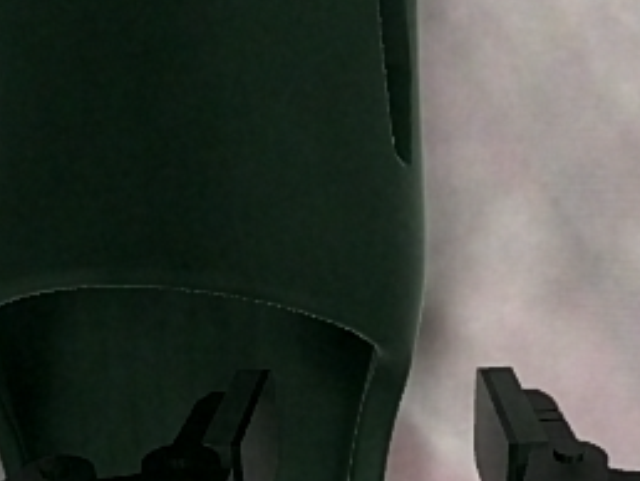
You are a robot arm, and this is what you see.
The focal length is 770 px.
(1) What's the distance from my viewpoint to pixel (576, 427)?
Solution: The range from the camera to pixel (576, 427) is 0.187 meters.
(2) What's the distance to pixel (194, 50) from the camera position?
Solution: Pixel (194, 50) appears at a camera distance of 0.122 meters.
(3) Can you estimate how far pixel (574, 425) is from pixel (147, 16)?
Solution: A string stretched from pixel (147, 16) to pixel (574, 425) would measure 0.141 meters.
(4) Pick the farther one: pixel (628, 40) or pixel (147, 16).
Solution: Ranking pixel (628, 40) and pixel (147, 16) by depth, the farther comes out as pixel (628, 40).
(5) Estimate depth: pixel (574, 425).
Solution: The depth of pixel (574, 425) is 0.187 meters.
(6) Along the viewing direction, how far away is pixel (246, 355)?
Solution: The range from the camera to pixel (246, 355) is 0.177 meters.
